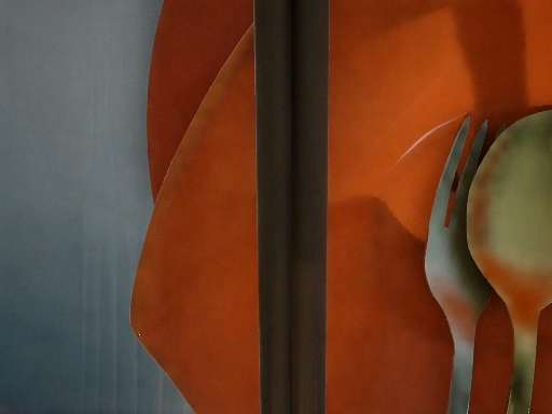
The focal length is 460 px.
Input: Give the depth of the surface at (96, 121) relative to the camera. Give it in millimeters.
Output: 179 millimeters
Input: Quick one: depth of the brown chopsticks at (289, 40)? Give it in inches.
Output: 1.9 inches
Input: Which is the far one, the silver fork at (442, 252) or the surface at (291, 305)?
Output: the silver fork at (442, 252)
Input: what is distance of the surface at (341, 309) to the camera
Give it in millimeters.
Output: 154 millimeters
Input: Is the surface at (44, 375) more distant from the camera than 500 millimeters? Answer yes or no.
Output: no
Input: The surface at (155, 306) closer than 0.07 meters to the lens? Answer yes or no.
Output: no
